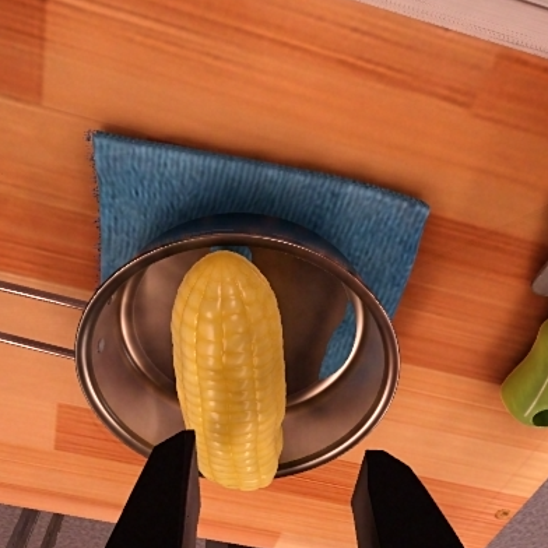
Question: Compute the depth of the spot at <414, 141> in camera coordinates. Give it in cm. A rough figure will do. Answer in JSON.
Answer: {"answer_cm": 15}

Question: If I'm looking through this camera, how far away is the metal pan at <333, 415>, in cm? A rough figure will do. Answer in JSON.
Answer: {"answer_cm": 18}

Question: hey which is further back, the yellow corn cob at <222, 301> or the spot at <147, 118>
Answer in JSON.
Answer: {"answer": "spot at <147, 118>"}

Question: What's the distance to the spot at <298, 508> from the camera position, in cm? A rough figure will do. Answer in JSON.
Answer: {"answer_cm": 24}

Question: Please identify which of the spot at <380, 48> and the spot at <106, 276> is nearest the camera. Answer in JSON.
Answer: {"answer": "spot at <380, 48>"}

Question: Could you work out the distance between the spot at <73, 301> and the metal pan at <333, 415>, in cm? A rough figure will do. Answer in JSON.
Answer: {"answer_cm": 10}

